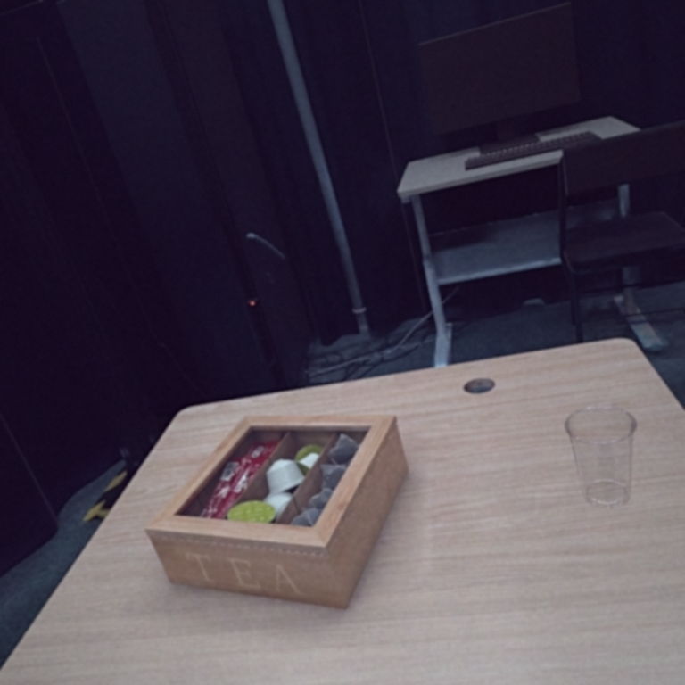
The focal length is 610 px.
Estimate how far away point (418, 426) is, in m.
0.890
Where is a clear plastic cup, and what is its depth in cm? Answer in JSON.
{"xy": [603, 443], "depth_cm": 60.8}
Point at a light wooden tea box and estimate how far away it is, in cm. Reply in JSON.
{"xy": [331, 499], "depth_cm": 64.5}
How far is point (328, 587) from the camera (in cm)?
60.9
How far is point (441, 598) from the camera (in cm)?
60.1
